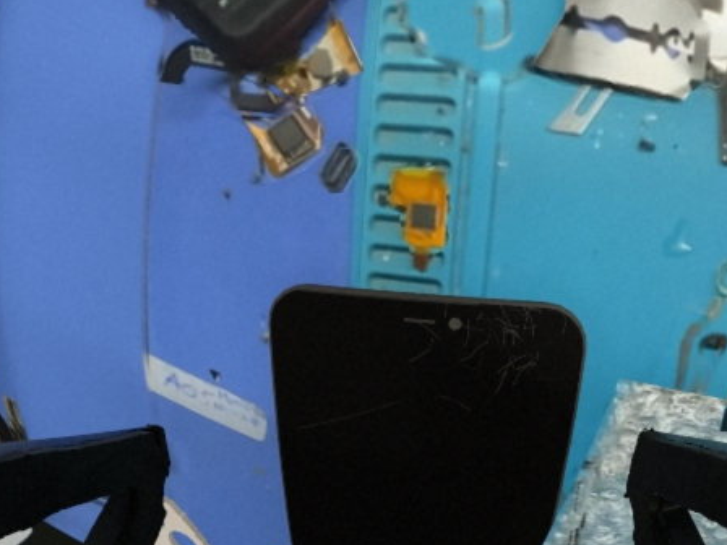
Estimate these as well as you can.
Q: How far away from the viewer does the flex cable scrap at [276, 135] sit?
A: 11.0 centimetres.
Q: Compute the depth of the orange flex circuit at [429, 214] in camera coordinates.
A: 10.3 centimetres.
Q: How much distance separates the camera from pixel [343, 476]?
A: 12.3 centimetres.
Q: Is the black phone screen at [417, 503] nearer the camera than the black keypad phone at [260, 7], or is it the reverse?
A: The black keypad phone.
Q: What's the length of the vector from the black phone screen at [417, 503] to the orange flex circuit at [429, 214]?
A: 7.2 centimetres.
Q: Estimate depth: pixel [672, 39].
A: 7.9 centimetres.
